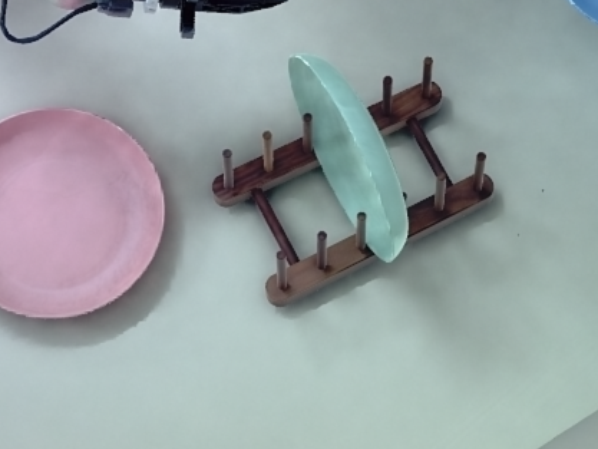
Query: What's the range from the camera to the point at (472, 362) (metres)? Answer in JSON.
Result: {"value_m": 3.1}
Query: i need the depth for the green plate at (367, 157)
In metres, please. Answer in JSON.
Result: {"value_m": 3.0}
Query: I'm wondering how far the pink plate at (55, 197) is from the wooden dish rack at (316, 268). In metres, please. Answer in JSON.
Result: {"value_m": 0.2}
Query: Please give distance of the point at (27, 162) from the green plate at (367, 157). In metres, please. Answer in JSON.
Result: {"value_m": 0.4}
